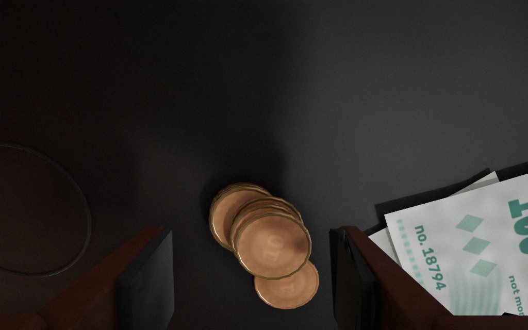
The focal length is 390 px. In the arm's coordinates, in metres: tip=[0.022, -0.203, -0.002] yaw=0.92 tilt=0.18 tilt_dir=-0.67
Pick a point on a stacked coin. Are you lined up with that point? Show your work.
Stacked coin: at (264, 237)
Going straight down, the gripper lands at: (254, 237)
Offset right in the image ≈ 0.003 m
Offset up in the image ≈ -0.001 m
Image right, in the arm's axes = (cos(yaw), sin(yaw)) = (cos(0.92), sin(0.92)) = (0.606, 0.796)
Image up, in the arm's axes = (-sin(yaw), cos(yaw)) = (-0.796, 0.606)
Move = offset right × image right + offset up × image up = 0.003 × (0.606, 0.796) + (-0.001) × (-0.796, 0.606) = (0.003, 0.002) m
Target = tip + move = (0.022, -0.203) + (0.003, 0.002) = (0.025, -0.201) m
Length of the move = √(0.003² + 0.002²) = 0.004 m
Lined up (within 0.02 m)? 0.004 < 0.02, so yes
